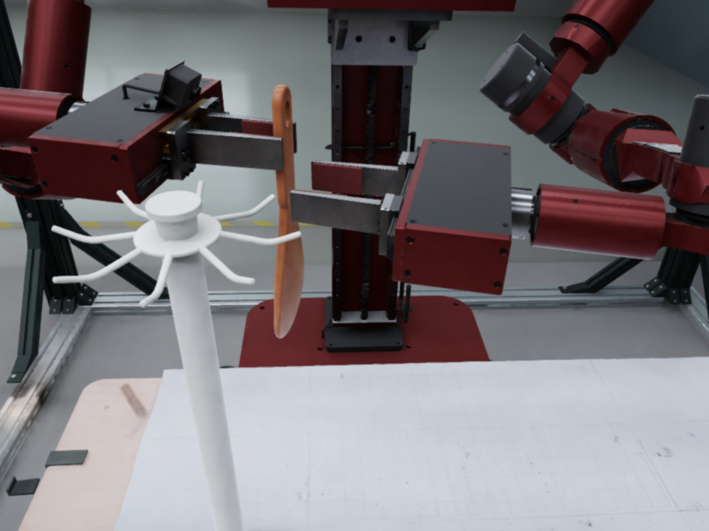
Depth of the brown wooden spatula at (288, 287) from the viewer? 511 mm
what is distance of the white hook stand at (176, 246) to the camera 274 mm
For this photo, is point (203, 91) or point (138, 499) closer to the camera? Point (203, 91)
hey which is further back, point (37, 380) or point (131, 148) Point (37, 380)
